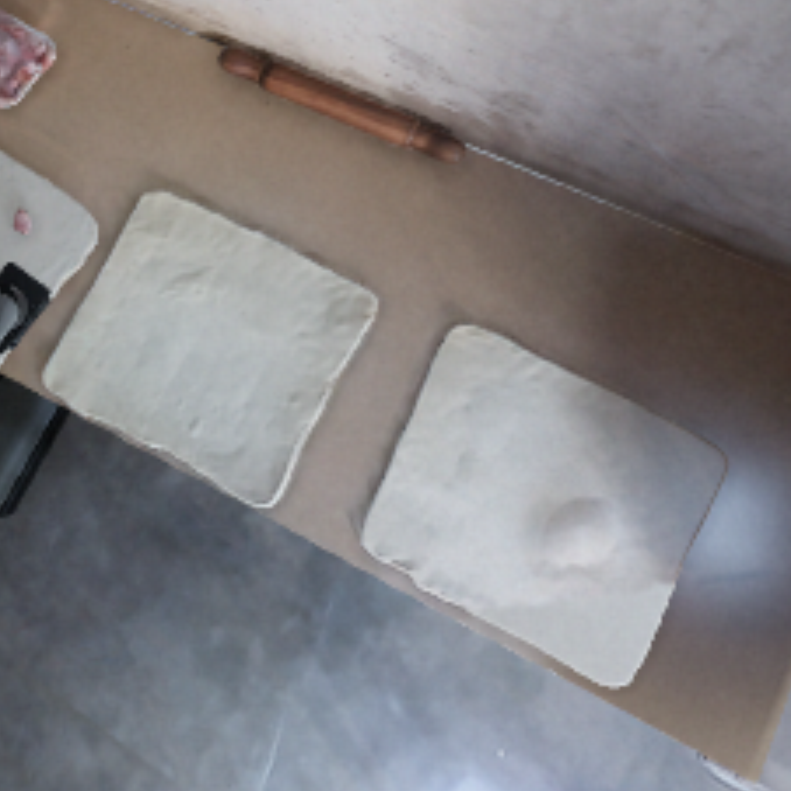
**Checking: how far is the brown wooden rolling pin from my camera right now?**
around 1153 mm

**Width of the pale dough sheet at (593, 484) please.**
around 395 mm

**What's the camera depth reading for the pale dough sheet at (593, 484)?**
around 1031 mm

